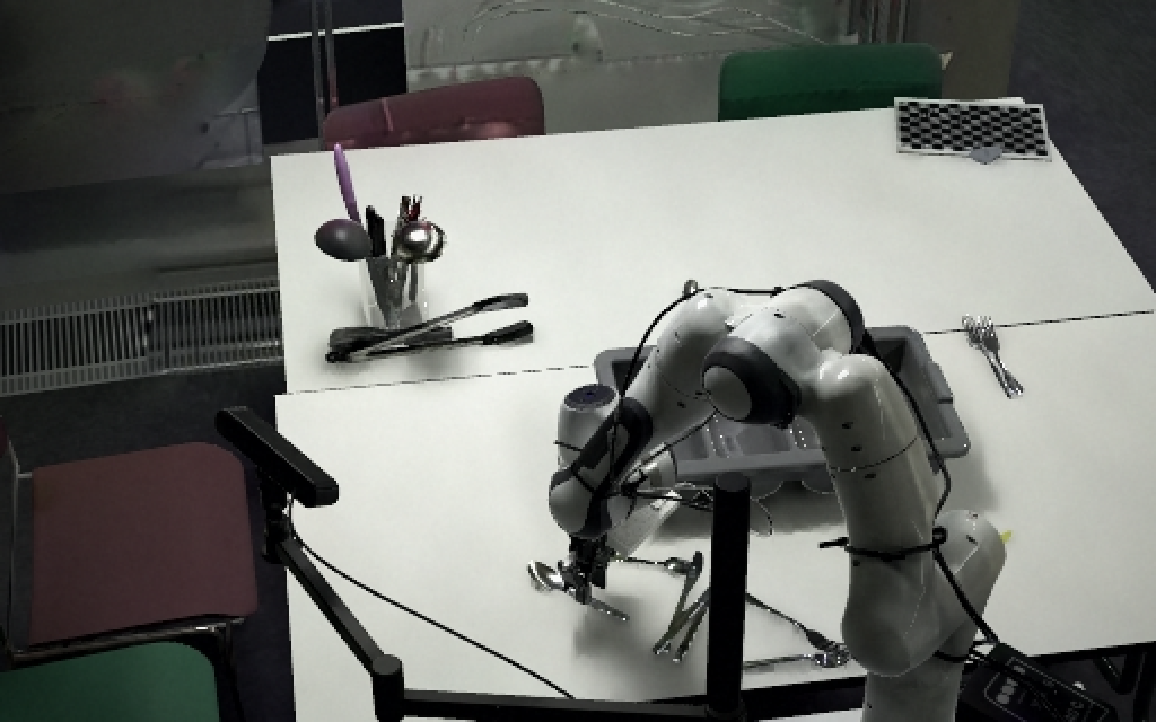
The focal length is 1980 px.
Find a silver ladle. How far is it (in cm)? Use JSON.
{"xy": [421, 235], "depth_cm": 310.4}
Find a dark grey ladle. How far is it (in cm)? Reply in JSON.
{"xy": [335, 244], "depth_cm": 311.4}
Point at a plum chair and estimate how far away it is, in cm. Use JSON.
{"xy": [184, 538], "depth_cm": 335.3}
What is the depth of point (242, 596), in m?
3.251
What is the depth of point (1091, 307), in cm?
341.1
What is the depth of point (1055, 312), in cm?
340.1
